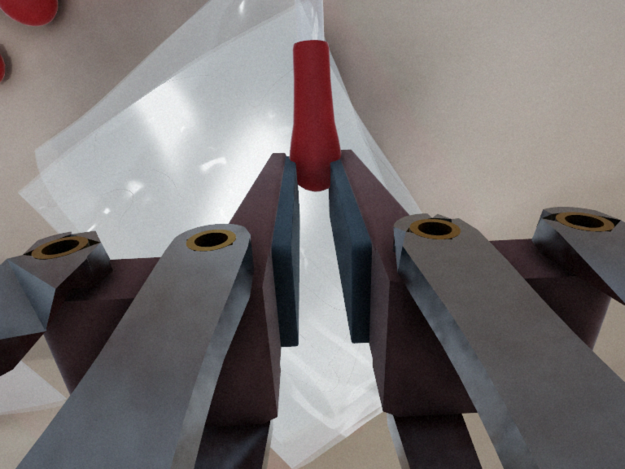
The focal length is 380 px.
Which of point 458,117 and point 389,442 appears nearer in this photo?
point 458,117

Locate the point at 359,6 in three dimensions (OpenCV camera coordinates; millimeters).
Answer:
(14, -69, 113)

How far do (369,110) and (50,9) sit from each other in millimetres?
98

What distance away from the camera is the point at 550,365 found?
26mm

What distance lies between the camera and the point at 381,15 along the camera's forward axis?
0.114m

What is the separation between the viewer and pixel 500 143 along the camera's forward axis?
0.129m

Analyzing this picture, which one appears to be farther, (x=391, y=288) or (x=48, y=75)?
(x=48, y=75)

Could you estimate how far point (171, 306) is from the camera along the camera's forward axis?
3.4 centimetres

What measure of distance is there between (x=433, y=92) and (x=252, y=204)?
83 millimetres

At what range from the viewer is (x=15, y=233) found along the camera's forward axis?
0.141 metres

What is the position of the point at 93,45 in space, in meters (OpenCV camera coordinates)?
(-0.069, -0.059, 0.117)

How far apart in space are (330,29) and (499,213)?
87 mm

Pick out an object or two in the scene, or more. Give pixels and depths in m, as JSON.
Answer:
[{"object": "red dropper", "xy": [321, 138], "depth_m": 0.098}]

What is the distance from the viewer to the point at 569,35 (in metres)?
0.116

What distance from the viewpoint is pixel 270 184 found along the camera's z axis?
3.22 inches

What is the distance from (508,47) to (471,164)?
37mm

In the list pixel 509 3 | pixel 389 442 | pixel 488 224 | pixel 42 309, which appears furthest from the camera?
pixel 389 442

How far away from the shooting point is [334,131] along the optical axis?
0.101m
